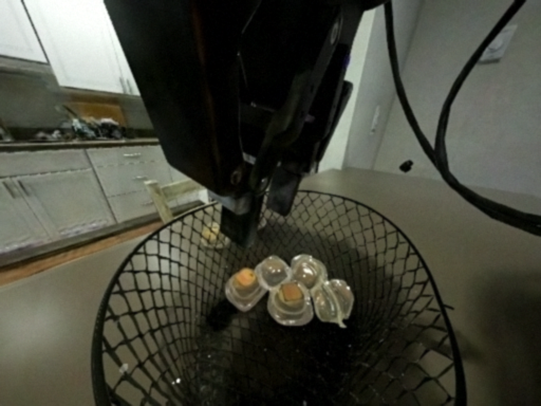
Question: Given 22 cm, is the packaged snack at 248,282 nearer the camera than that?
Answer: yes

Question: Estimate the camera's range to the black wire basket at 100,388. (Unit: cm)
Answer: 4.4 cm

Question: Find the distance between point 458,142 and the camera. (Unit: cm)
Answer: 97.0 cm

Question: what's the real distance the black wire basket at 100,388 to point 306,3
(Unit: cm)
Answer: 12.4 cm

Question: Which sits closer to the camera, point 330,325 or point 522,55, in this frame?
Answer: point 330,325

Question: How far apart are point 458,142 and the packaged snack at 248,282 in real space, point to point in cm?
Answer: 147.1 cm

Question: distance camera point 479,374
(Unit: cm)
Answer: 13.1 cm

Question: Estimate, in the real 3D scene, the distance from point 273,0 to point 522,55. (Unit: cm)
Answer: 153.1 cm

